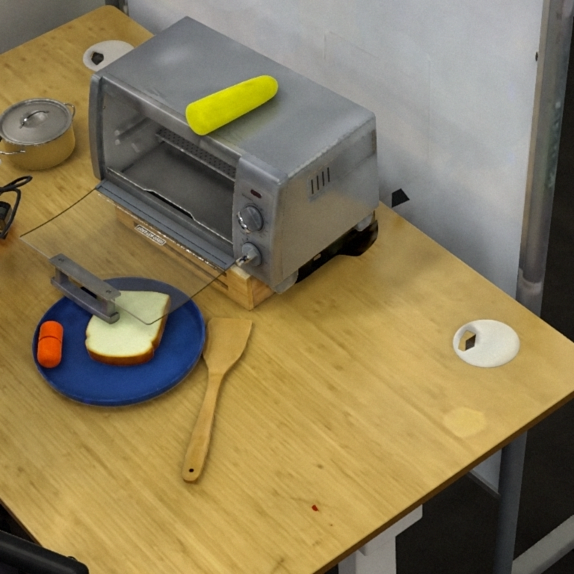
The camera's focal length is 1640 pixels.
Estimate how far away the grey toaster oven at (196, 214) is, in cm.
239.3
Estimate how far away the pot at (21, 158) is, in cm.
263.8
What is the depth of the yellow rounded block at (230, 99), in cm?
229.6
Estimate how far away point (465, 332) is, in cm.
230.3
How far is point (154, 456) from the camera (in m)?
2.172
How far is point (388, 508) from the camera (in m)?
2.086
